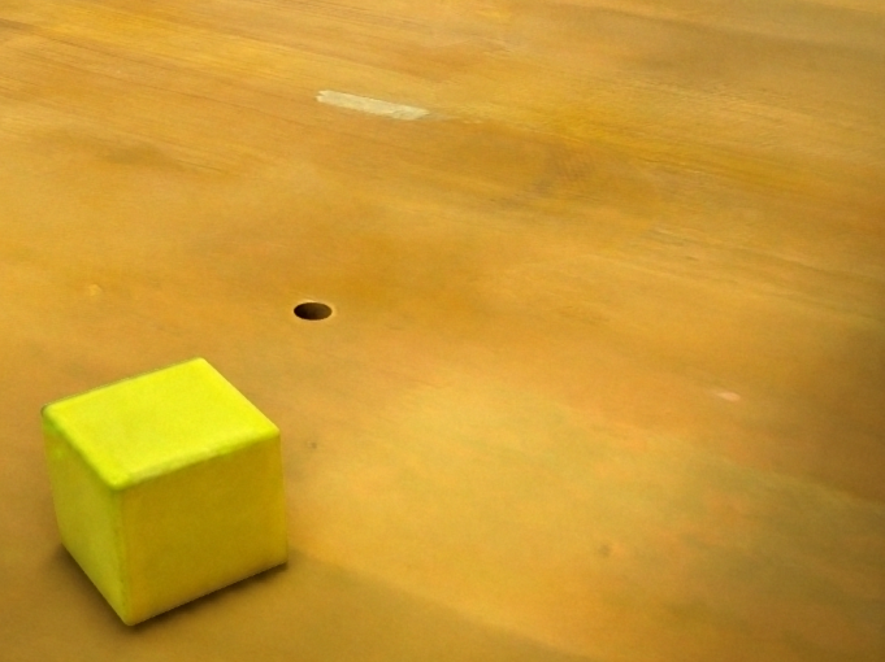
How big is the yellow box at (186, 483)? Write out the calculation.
True size ≈ 4.4 cm
Endpoints: (58, 524), (281, 453)
Size in pixels = √((281 - 58)² + (524 - 453)²) = 234 px
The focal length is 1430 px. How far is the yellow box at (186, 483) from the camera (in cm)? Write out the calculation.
Depth = focal length × true size / size in pixels = 1430 × 4.4 / 234 = 26.9 cm
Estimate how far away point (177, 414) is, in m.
0.255
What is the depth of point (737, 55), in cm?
56.2
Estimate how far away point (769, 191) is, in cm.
43.8
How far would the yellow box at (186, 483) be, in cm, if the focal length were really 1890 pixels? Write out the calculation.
Depth = focal length × true size / size in pixels = 1890 × 4.4 / 234 = 35.5 cm
